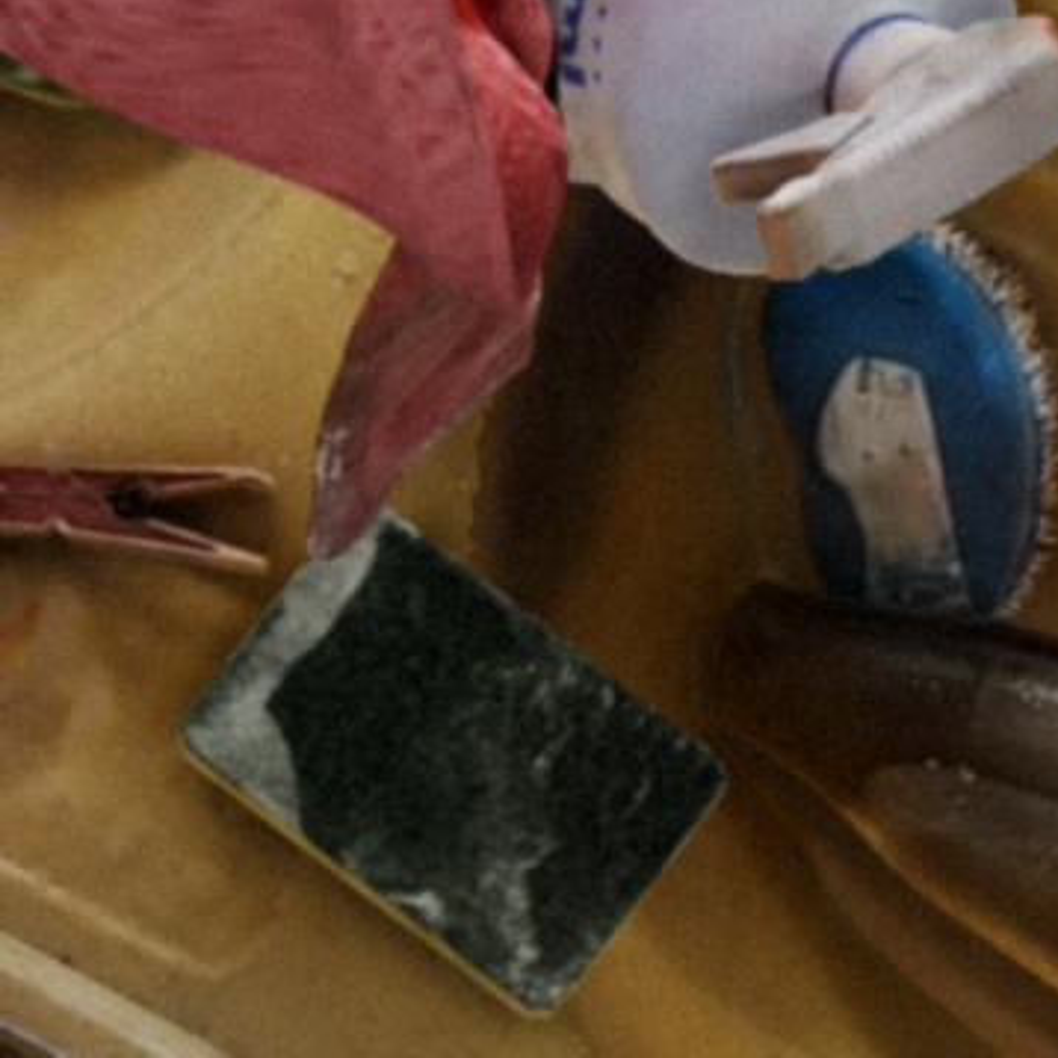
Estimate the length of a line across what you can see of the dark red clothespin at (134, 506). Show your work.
True span ≈ 1.8 cm
Endpoints: (131, 552), (138, 467)
Span in pixels = √((138 − 131)² + (552 − 467)²) = 85 px
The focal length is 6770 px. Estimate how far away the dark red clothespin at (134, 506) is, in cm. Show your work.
Distance from the camera = focal length × true span / span in pixels = 6770 × 1.8 / 85 = 143.4 cm
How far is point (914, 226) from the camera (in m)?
1.239
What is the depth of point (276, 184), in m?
1.498
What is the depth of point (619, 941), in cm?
151.8
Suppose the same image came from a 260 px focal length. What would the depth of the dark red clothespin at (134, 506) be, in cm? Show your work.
Distance from the camera = focal length × true span / span in pixels = 260 × 1.8 / 85 = 5.5 cm
